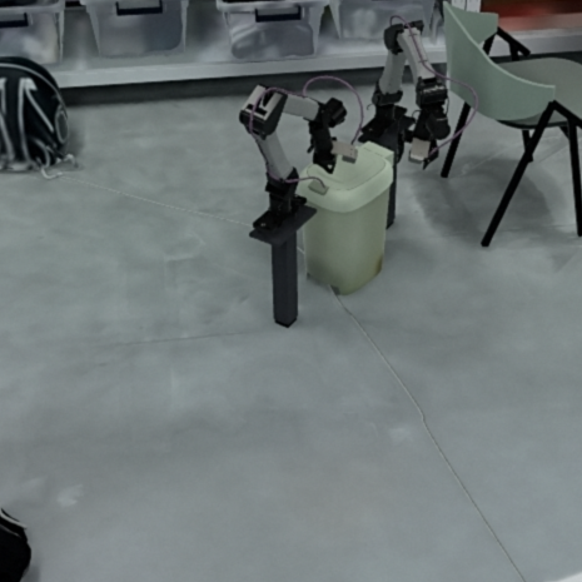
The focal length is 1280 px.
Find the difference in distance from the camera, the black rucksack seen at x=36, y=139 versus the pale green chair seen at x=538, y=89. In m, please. 0.71
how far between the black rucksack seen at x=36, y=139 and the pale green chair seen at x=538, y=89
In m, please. 1.82
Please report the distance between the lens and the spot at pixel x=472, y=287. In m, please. 4.15
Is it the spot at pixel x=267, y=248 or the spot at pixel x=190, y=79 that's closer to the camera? spot at pixel x=267, y=248
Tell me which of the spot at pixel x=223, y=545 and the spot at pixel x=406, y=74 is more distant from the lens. spot at pixel x=406, y=74
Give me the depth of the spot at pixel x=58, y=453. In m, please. 3.59
